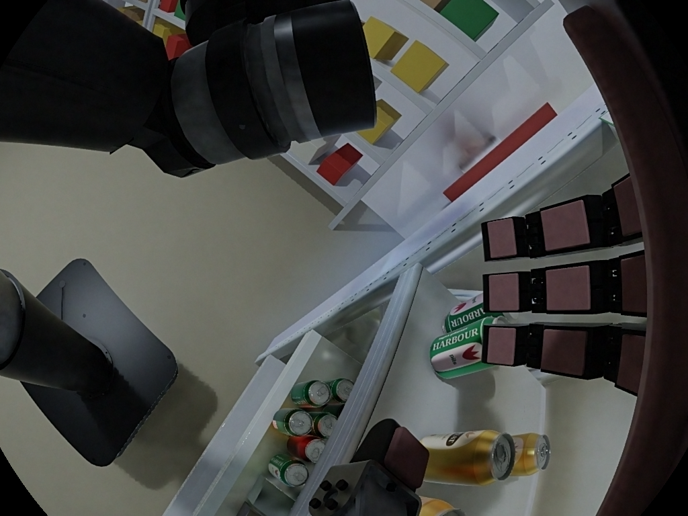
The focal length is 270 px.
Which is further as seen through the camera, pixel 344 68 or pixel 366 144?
pixel 366 144

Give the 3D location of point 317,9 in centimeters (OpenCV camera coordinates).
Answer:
(-1.5, -14.3, 10.9)

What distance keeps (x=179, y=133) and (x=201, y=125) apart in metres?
0.023

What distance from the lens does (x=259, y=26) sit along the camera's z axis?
0.117 metres

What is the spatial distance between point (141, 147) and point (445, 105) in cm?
139.0

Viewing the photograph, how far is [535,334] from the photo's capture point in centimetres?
13.4

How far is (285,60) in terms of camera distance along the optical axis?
0.114m

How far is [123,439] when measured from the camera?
1.666ft

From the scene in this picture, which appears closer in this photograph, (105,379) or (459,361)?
(459,361)

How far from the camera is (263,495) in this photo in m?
0.407

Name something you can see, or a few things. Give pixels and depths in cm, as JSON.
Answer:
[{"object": "gold can", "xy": [461, 456], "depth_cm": 20.5}, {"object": "green can", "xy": [281, 470], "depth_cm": 43.1}]

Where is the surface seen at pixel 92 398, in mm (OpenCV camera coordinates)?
(-800, 448, 508)

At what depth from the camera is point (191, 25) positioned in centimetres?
12.0

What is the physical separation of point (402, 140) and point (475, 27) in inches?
39.90

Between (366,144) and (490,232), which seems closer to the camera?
(490,232)

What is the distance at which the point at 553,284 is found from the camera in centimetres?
12.1

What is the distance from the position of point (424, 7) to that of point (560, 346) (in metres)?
1.463

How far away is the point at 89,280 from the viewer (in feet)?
2.177
